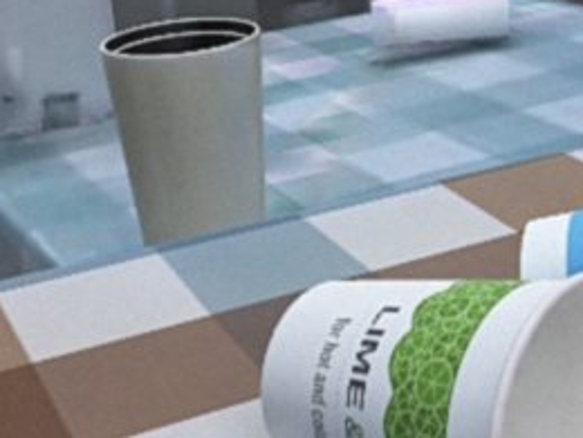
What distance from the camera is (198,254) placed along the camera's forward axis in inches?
20.25

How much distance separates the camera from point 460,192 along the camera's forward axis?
55.0 centimetres

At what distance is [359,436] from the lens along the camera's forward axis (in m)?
0.310

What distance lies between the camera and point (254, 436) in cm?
38.2

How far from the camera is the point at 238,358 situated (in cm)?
42.9

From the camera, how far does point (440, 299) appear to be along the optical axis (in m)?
0.310

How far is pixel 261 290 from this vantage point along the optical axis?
477 mm

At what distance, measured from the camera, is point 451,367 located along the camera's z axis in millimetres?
290
